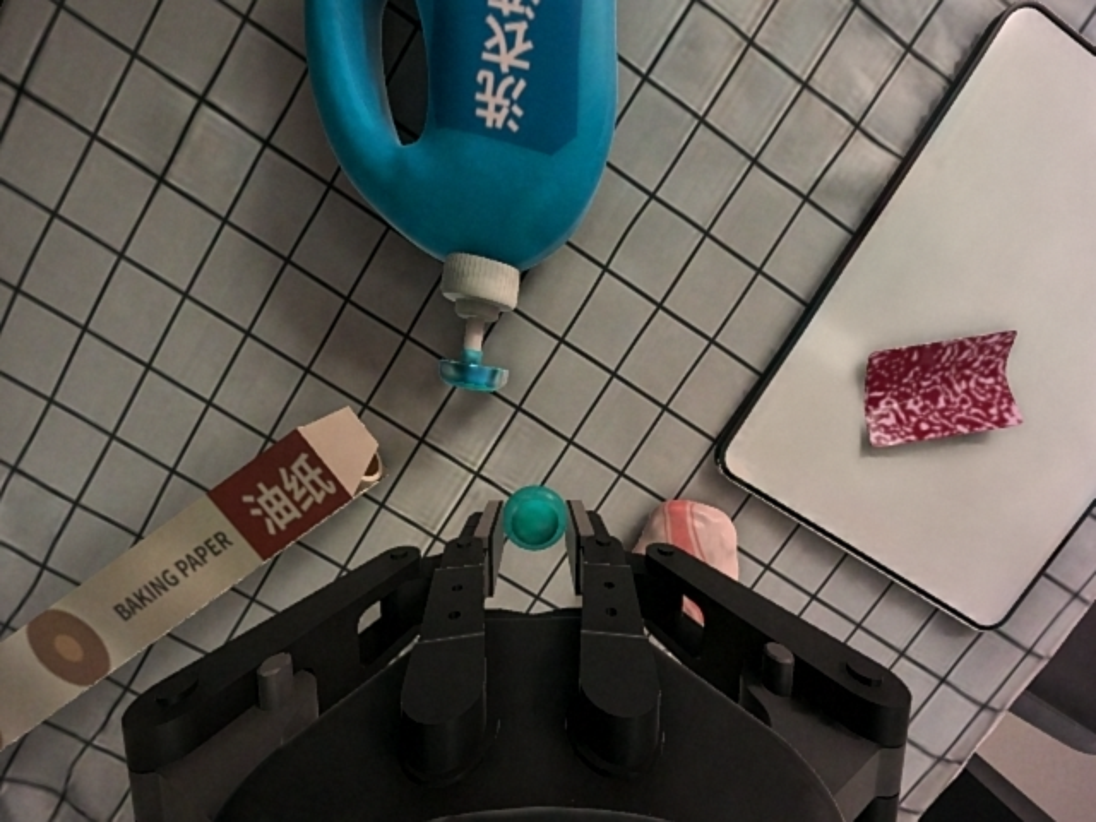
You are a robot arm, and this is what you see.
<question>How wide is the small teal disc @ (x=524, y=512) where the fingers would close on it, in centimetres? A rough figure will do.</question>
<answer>Looks like 3cm.</answer>
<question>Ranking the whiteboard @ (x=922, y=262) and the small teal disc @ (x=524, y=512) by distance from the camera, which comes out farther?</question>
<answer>My answer is the whiteboard.</answer>
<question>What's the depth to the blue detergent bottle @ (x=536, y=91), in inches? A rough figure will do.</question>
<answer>5in from the camera.</answer>
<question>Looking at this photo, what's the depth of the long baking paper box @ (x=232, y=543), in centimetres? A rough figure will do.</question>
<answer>I'd say 16cm.</answer>
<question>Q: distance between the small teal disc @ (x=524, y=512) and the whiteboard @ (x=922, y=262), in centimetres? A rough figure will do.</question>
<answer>About 26cm.</answer>
